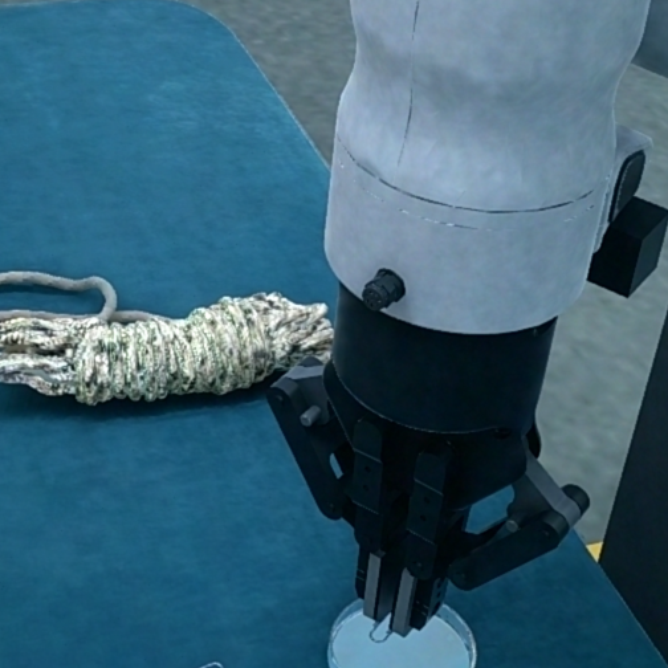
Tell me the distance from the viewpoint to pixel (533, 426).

It's roughly 53.5 cm from the lens.

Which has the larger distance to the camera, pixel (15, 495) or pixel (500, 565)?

Pixel (15, 495) is the more distant one.

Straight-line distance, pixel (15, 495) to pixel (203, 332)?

That's roughly 11.9 cm.

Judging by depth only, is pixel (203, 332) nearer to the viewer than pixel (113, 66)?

yes

